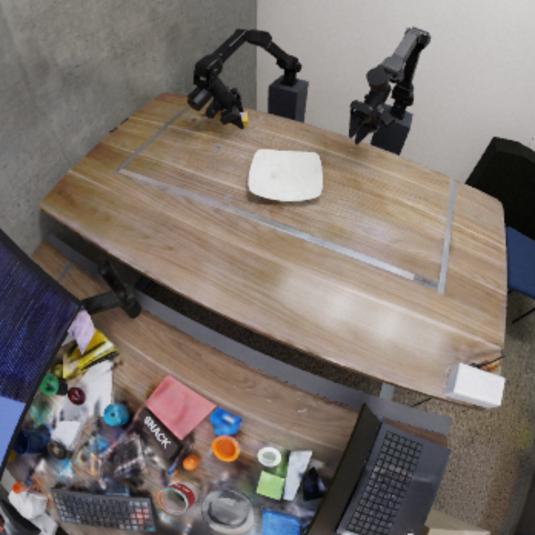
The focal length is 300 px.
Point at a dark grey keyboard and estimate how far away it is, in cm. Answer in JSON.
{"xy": [128, 512], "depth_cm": 41.6}
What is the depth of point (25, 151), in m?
0.613
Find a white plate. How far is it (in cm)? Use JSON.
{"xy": [280, 180], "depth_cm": 83.7}
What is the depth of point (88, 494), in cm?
41.5
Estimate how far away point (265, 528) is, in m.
0.434
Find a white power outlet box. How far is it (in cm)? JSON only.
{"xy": [486, 392], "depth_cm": 50.7}
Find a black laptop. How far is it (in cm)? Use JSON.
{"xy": [406, 488], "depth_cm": 51.7}
